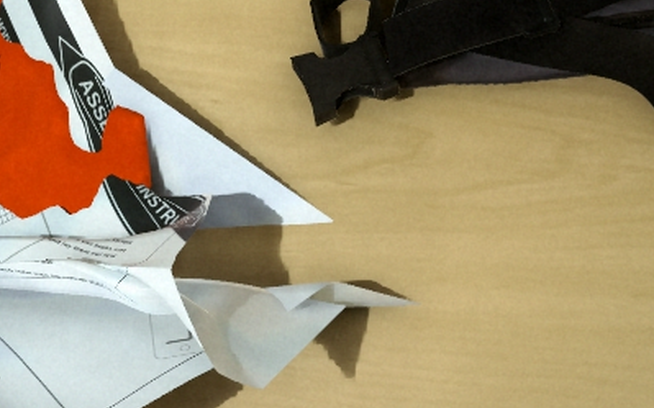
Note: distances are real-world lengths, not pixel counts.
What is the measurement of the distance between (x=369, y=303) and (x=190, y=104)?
0.415ft

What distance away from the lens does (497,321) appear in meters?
1.18

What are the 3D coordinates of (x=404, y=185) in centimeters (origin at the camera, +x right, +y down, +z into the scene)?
(3.3, -0.8, 121.0)

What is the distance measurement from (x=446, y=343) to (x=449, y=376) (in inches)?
0.57

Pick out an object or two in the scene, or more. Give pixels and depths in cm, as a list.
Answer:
- white papers (27, 292): 119.2 cm
- black belt (425, 43): 120.0 cm

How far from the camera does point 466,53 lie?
121.2 centimetres

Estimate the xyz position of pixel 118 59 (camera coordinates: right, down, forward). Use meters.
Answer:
(-0.093, -0.064, 1.252)

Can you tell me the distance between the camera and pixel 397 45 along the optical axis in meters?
1.20

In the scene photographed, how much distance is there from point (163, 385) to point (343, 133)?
0.17 meters

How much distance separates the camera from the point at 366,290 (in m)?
1.17

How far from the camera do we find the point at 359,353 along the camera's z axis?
1185 mm

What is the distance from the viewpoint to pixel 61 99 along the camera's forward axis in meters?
1.22

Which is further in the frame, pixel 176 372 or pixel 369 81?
pixel 369 81

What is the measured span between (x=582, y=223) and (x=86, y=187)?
0.21 meters

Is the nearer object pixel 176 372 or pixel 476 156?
pixel 176 372

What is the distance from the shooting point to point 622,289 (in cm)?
117.9

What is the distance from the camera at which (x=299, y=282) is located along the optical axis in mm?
1200
